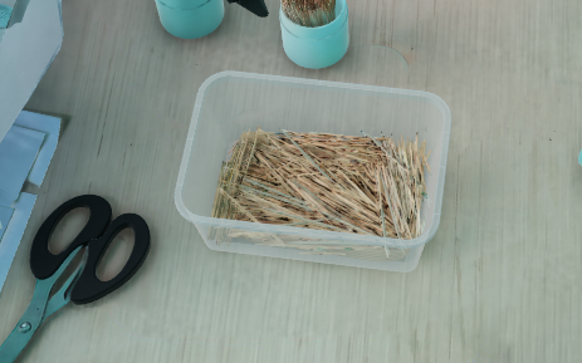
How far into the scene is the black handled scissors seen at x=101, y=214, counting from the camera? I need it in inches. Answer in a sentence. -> In camera coordinates, the black handled scissors seen at x=101, y=214 has a depth of 37.0 in.
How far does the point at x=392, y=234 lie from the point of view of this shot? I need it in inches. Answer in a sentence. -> The camera is separated from the point at x=392, y=234 by 35.7 in.
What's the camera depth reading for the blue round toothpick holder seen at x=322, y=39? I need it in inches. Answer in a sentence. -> The blue round toothpick holder seen at x=322, y=39 is at a depth of 38.0 in.
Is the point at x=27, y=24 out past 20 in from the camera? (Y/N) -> Y.
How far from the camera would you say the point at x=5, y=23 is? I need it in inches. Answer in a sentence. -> The camera sees the point at x=5, y=23 at a depth of 39.9 in.
